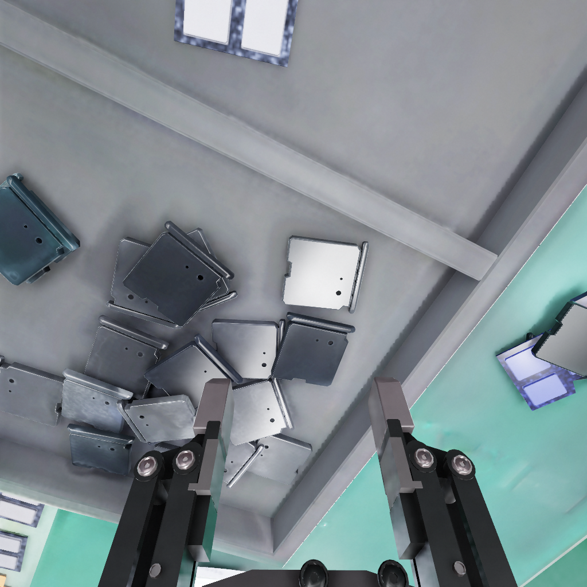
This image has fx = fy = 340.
> Say which is more distant from the camera: the notched square plate located at (314, 286) or pixel (0, 551).
[1] the notched square plate located at (314, 286) [2] pixel (0, 551)
[2] pixel (0, 551)
> dist the dark square plate located at (13, 243) to pixel (0, 551)?
[1] 57.2 centimetres [2] 29.1 centimetres
[2] 29.1 centimetres
> Which object has the greater depth, pixel (566, 291) or the dark square plate located at (13, 243)?
[1] pixel (566, 291) [2] the dark square plate located at (13, 243)
[1] pixel (566, 291)
> Find the distance between pixel (198, 349) and the camera.
[1] 56.3 centimetres [2] 97.9 centimetres [3] 18.6 centimetres [4] 32.4 centimetres
[3] 18.6 centimetres
> Estimate how far from the lens pixel (581, 442) is.
[1] 14.3 centimetres [2] 24.4 centimetres [3] 41.7 centimetres
[2] 24.4 centimetres
